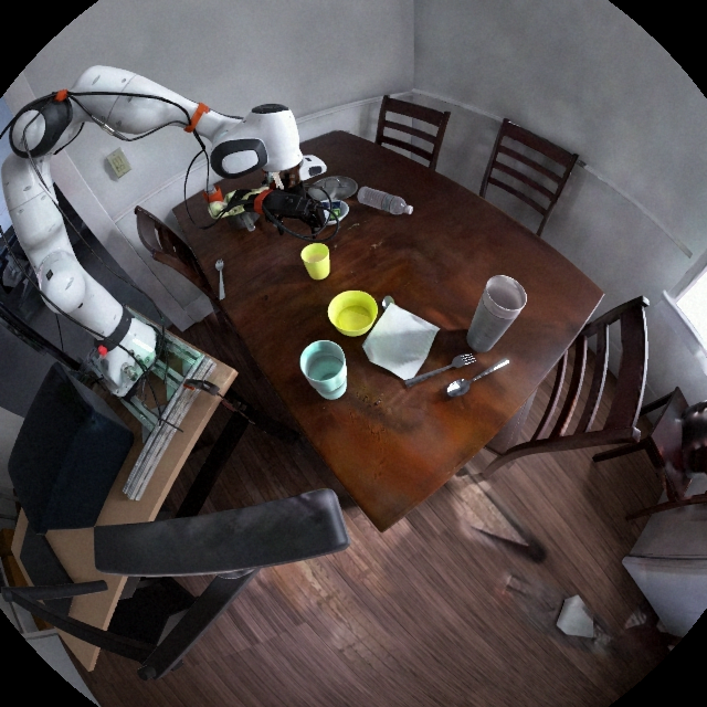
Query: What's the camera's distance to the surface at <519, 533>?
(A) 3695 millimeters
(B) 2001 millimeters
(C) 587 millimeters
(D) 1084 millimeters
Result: (D)
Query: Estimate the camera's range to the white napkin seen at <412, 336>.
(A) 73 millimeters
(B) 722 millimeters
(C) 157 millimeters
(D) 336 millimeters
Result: (B)
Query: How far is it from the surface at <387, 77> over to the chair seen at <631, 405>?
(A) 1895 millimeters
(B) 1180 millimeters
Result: (A)
